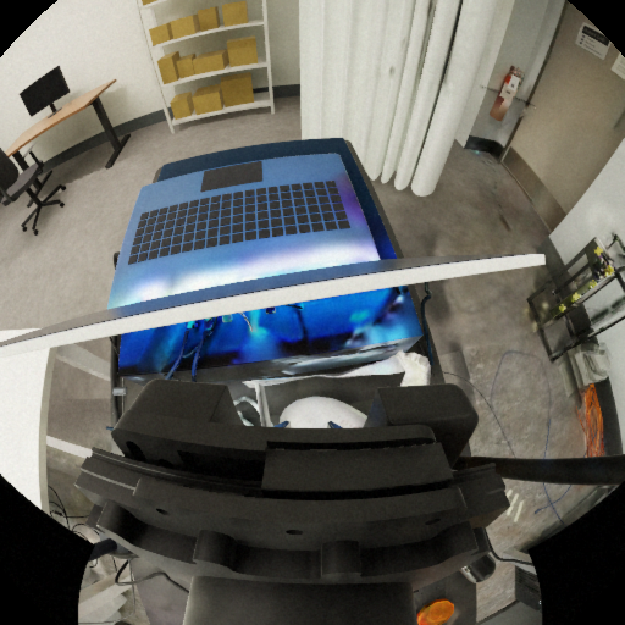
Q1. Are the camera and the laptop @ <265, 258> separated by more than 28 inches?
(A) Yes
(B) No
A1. (B)

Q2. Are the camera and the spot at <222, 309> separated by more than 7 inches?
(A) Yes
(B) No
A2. (B)

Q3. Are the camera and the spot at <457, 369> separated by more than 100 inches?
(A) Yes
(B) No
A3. (B)

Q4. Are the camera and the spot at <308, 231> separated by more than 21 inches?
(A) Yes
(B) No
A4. (B)

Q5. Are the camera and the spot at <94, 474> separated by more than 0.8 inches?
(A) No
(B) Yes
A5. (B)

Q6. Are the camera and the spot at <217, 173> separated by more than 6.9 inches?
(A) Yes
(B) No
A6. (A)

